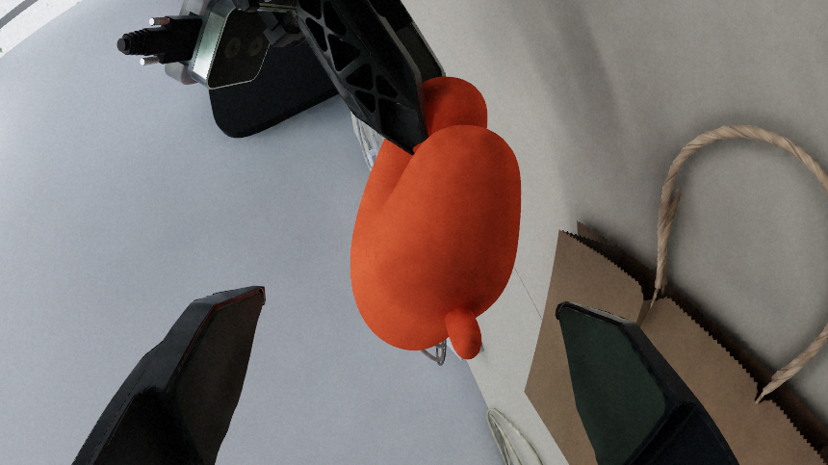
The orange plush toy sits 3.5 cm from the gripper's fingertips.
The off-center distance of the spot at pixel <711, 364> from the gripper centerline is 14.1 cm to the right.
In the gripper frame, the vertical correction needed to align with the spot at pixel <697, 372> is 4.8 cm down.
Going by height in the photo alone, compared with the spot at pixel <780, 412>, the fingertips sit higher.
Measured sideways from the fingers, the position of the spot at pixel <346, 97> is 2.4 cm to the left.
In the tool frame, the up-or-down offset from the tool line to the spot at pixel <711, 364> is 4.0 cm down.
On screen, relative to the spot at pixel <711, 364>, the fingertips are higher.
